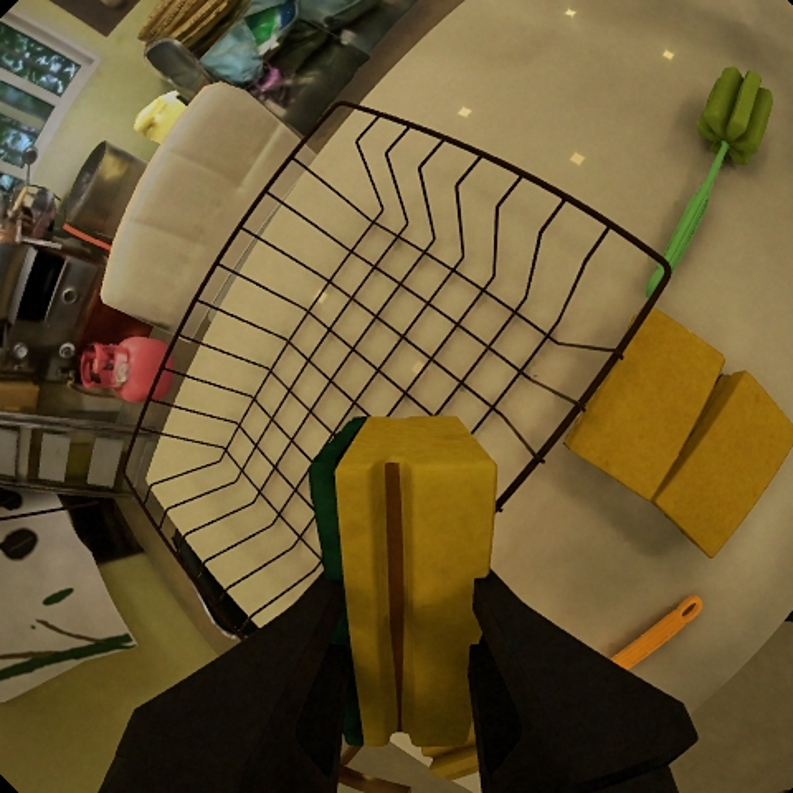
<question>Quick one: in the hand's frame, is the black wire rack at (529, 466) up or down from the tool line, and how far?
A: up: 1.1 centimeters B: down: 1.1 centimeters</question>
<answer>B</answer>
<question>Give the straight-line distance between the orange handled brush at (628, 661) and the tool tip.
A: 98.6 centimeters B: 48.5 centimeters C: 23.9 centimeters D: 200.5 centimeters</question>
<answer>C</answer>
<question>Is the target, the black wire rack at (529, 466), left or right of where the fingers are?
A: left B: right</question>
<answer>B</answer>
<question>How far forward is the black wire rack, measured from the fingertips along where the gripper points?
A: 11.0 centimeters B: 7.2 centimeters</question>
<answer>B</answer>
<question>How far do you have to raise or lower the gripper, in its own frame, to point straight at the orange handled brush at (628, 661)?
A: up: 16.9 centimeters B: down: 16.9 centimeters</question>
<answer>B</answer>
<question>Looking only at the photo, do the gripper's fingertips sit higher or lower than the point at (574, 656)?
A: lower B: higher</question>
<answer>B</answer>
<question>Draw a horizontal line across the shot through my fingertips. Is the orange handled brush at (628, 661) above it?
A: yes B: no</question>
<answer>B</answer>
